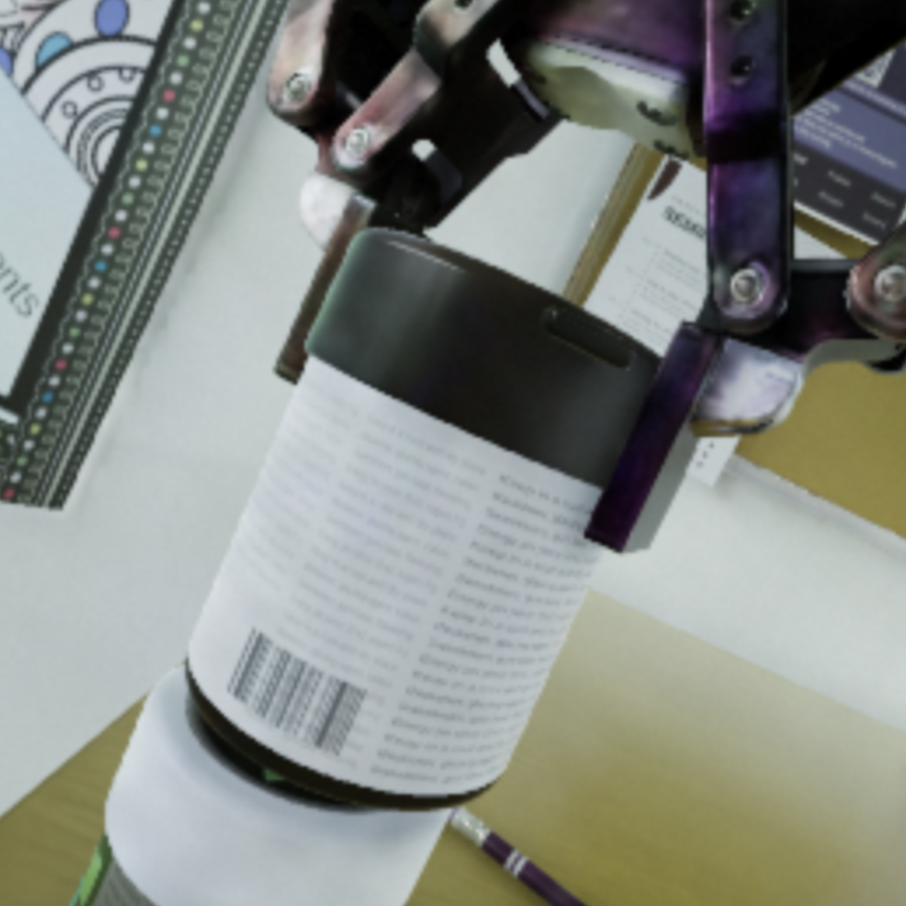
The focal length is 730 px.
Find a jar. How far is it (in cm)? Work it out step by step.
Position in the image: (327, 596)
Edge pixels: (305, 786), (466, 434)
Apparent span = √((466 - 305)² + (786 - 434)²) = 387 px
Real span ≈ 5.7 cm
Distance = focal length × real span / apparent span = 730 × 5.7 / 387 = 10.8 cm
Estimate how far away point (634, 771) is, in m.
0.39
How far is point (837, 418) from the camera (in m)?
0.78
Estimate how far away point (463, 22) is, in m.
0.12
